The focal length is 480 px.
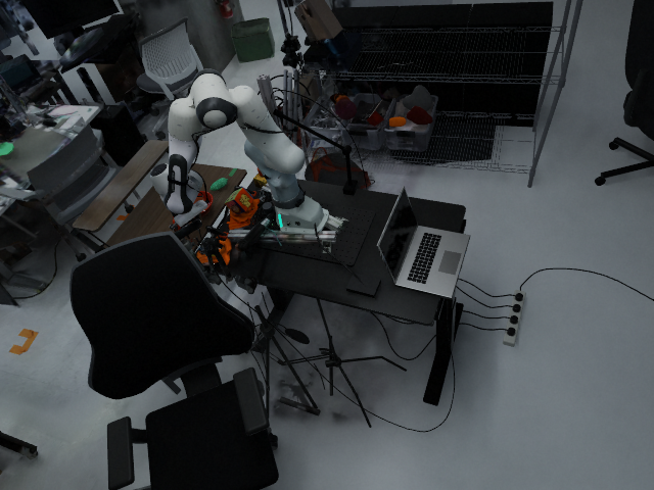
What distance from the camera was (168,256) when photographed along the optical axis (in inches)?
63.17

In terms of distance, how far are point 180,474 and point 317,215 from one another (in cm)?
106.1

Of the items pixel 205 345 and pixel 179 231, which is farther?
pixel 205 345

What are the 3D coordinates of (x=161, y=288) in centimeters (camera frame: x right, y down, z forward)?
(-56.4, 14.8, 164.4)

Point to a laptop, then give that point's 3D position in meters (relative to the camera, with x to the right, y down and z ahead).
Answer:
(422,260), at (0.360, 0.060, 1.815)

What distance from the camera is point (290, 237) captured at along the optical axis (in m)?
1.953

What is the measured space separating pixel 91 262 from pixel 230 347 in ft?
1.961

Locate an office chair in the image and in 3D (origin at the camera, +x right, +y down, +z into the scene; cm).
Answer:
(122, 304), at (-69.5, 20.3, 163.3)

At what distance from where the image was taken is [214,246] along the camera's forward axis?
173.9cm

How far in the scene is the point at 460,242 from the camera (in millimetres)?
1848

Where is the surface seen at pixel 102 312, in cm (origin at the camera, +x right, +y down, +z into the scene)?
(-75.1, 22.8, 161.2)

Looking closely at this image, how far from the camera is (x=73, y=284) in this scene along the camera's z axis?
5.148 ft

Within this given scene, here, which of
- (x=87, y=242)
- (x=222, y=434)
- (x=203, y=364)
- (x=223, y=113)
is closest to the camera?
(x=223, y=113)

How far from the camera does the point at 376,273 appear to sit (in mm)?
1829

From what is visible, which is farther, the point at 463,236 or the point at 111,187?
the point at 111,187

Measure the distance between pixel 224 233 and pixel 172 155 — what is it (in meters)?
0.538

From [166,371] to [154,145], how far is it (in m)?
1.163

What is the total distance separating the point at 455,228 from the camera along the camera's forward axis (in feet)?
6.294

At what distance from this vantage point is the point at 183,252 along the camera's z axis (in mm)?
1608
